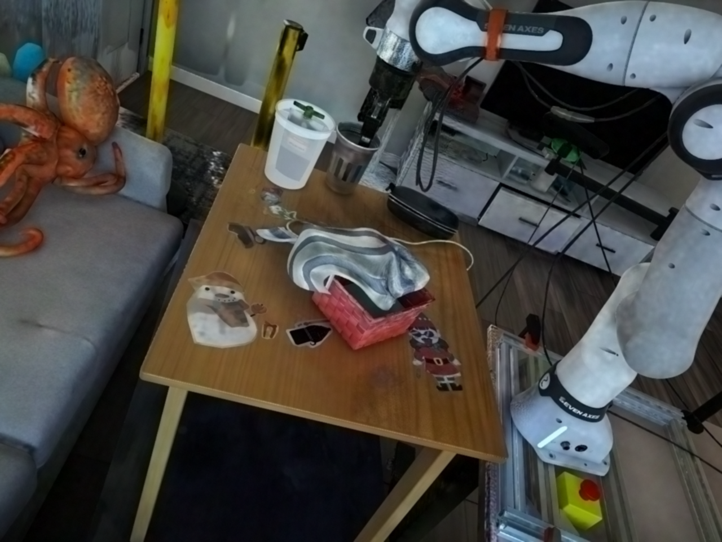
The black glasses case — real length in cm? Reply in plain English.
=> Maybe 15.7 cm.
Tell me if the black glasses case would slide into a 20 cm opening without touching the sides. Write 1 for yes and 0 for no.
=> 1
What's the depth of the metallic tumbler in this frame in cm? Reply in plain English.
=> It's 100.5 cm away.
